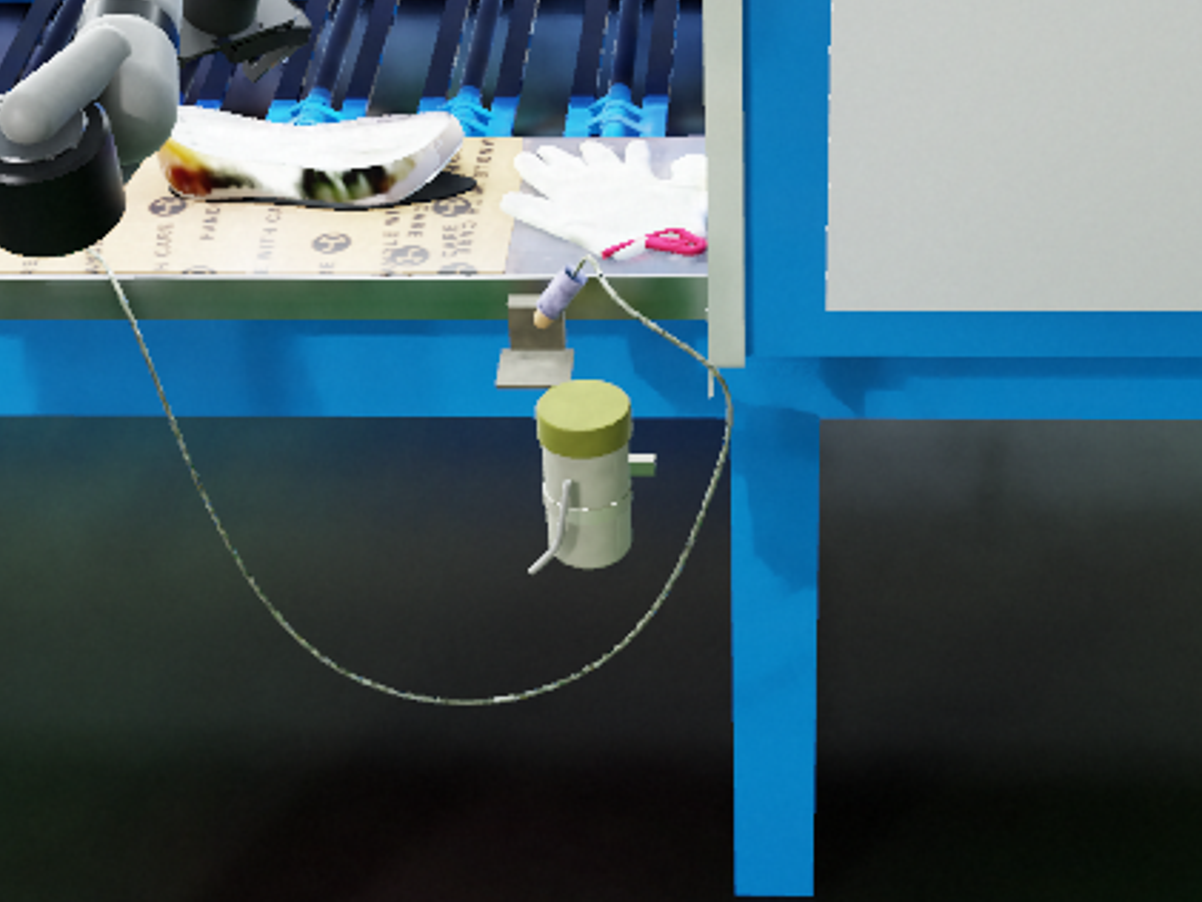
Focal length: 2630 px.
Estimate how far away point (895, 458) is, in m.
3.321
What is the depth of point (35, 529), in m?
3.300
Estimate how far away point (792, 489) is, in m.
2.399
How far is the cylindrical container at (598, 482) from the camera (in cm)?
216.1
